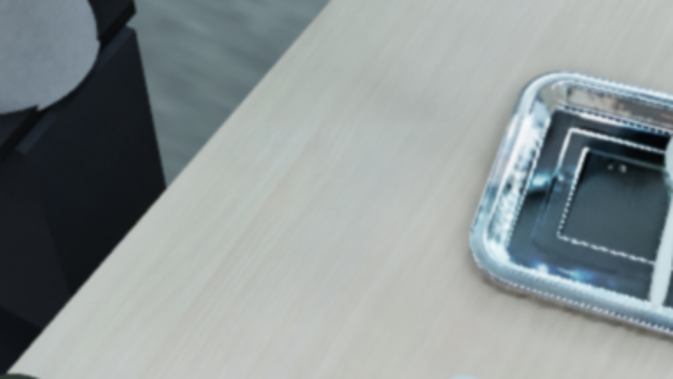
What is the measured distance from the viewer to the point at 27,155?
1.00 meters

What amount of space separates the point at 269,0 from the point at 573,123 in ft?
3.70

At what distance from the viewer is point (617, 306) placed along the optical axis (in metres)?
0.90

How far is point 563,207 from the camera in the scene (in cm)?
96.0

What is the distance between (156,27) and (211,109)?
7.20 inches

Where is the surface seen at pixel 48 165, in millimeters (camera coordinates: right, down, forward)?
(-217, -18, 1039)

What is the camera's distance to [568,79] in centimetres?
100.8

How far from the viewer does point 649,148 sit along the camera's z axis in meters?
0.99

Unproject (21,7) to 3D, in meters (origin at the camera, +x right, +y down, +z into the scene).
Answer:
(-0.218, -0.126, 0.952)

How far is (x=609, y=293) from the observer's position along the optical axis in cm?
91.7

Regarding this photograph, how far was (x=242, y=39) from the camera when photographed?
202.7 cm

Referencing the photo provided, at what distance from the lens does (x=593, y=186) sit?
3.184 feet

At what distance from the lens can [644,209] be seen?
95.8cm

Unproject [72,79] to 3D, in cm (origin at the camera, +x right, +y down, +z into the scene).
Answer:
(-19.5, -8.1, 101.9)
